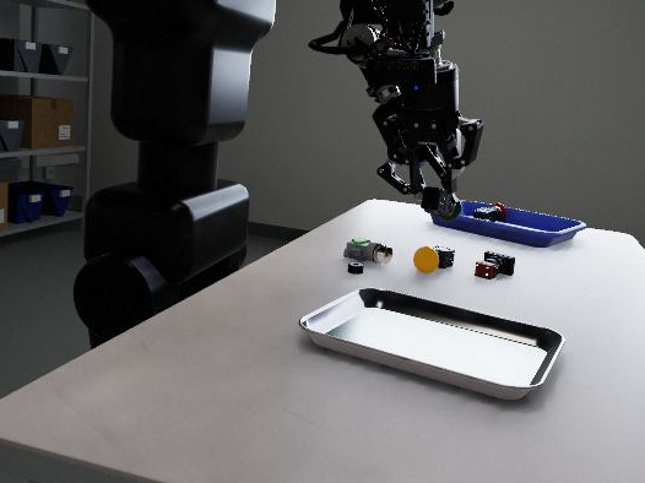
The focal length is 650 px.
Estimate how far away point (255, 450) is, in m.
0.438
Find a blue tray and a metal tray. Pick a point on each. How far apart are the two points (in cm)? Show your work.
Blue tray: at (530, 223), depth ≈ 138.0 cm
Metal tray: at (375, 334), depth ≈ 67.4 cm
Gap in the image plane ≈ 38.2 cm
Depth gap = 138.0 − 67.4 = 70.6 cm
Total distance = √(gap in the image plane² + depth gap²) = √(38.2² + 70.6²) = 80.3 cm
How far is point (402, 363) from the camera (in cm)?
58.2
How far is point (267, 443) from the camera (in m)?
0.448
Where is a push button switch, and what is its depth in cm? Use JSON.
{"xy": [433, 204], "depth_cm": 90.0}
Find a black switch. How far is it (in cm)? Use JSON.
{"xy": [488, 269], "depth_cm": 93.2}
